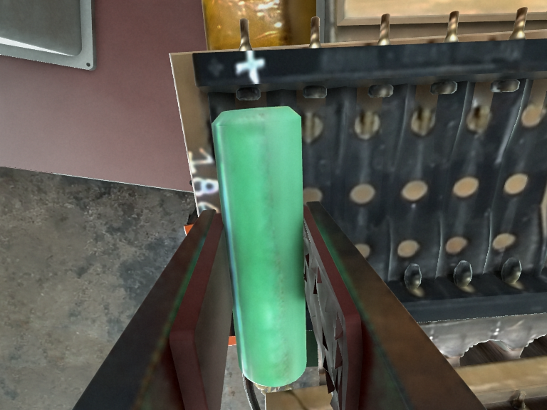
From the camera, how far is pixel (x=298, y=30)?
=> About 13.0 in
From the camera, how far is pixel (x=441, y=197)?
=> About 4.5 in
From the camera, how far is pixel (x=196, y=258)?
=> About 2.1 in
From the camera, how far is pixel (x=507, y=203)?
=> About 4.7 in
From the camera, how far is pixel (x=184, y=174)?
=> About 23.0 in
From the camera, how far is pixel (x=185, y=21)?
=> About 19.6 in
